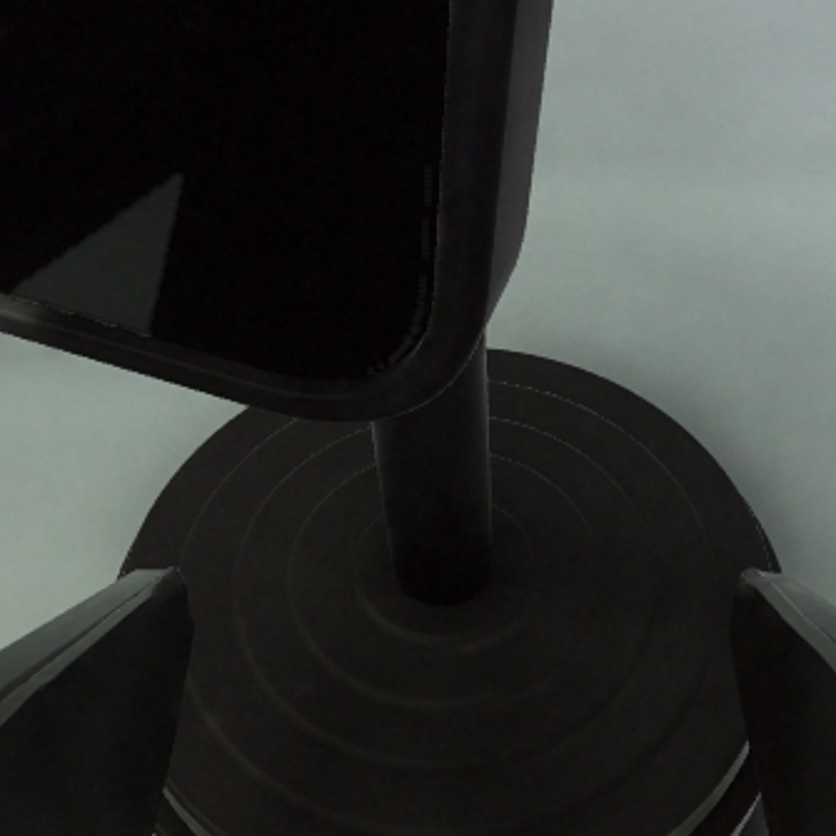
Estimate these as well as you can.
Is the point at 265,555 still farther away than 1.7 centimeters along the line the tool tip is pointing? yes
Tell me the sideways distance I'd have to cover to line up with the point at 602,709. 2.1 centimeters to the right
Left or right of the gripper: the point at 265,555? left
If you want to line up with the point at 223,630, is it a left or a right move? left
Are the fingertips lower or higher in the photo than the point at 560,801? higher
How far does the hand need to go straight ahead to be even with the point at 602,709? 0.6 centimeters
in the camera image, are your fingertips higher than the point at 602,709 yes
